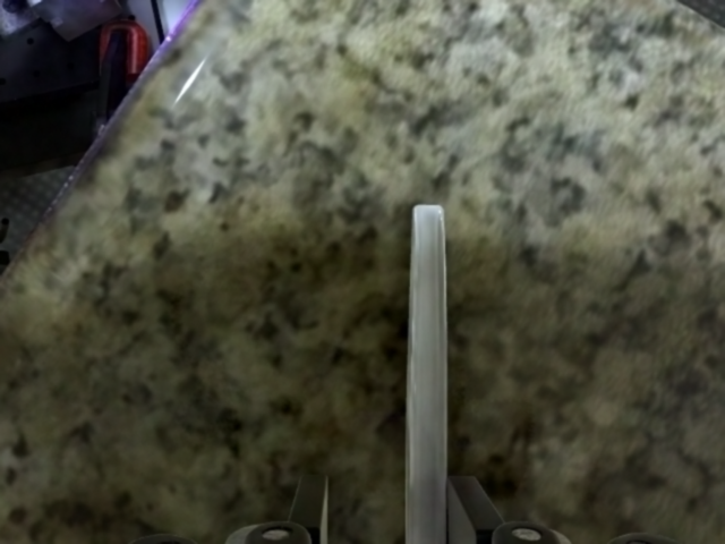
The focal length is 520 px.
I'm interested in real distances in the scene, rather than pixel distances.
### Distance, the spot at column 683, row 41 to the spot at column 472, row 62?
It's about 2.4 inches.

### What's the range from the camera to the spot at column 250, row 333?
Its depth is about 5.7 inches.

### Tell me how far it is between the spot at column 408, row 317 and the spot at column 250, row 333.
Just about 1.7 inches.

### Quick one: depth of the spot at column 683, row 41?
5.9 inches.

